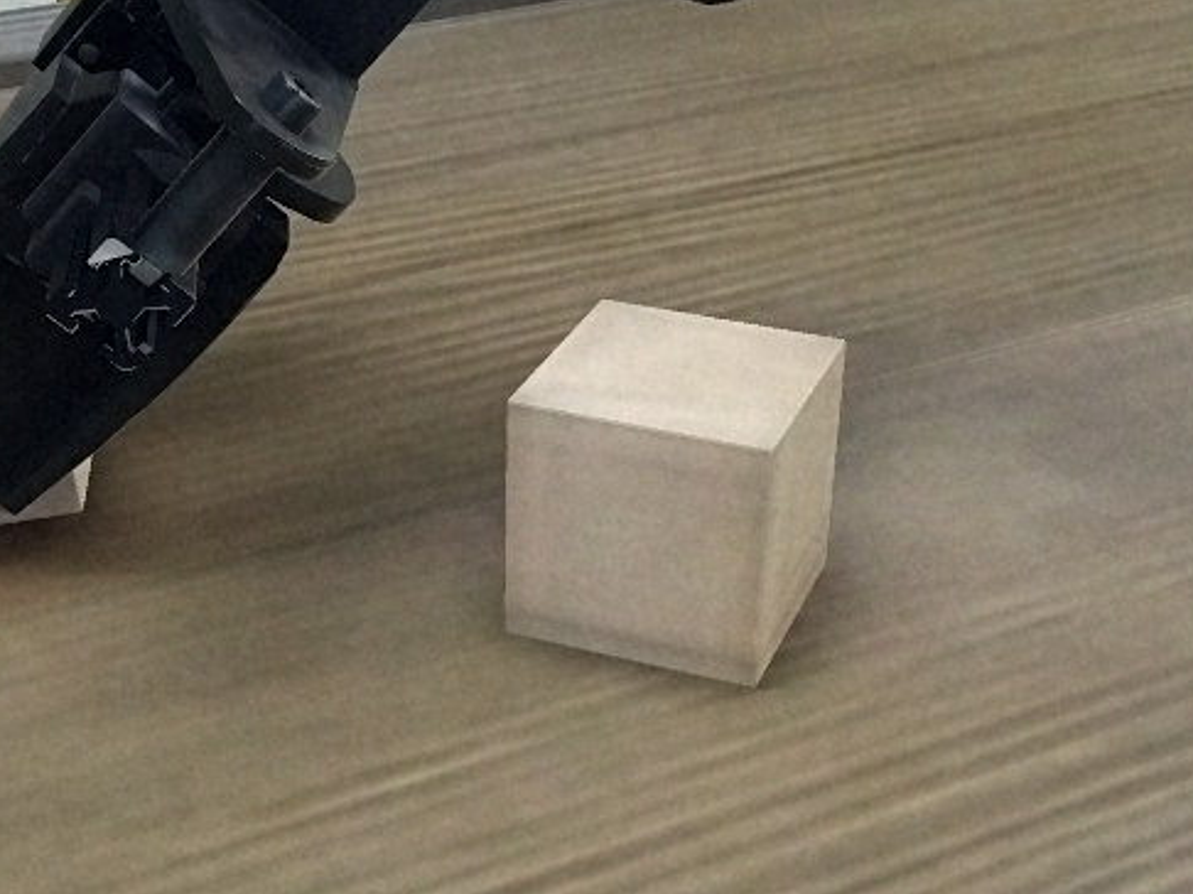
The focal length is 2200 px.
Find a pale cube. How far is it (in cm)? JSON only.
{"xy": [681, 539], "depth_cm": 22.6}
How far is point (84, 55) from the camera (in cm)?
25.7
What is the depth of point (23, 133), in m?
0.220
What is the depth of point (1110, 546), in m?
0.258
